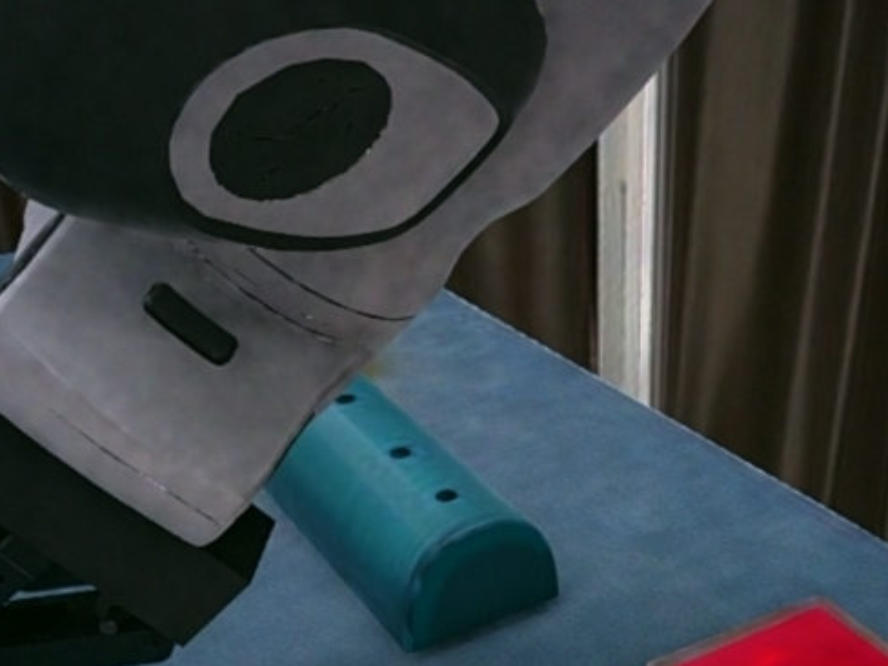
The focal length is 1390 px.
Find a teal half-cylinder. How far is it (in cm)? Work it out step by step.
Location: (388, 486)
Edges: (349, 588), (474, 471)
Size in pixels = √((474 − 349)² + (588 − 471)²) = 171 px
Real size ≈ 6.2 cm
Depth = focal length × real size / size in pixels = 1390 × 6.2 / 171 = 50.4 cm
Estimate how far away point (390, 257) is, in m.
0.316
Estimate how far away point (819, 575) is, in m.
0.517
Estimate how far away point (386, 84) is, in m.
0.233
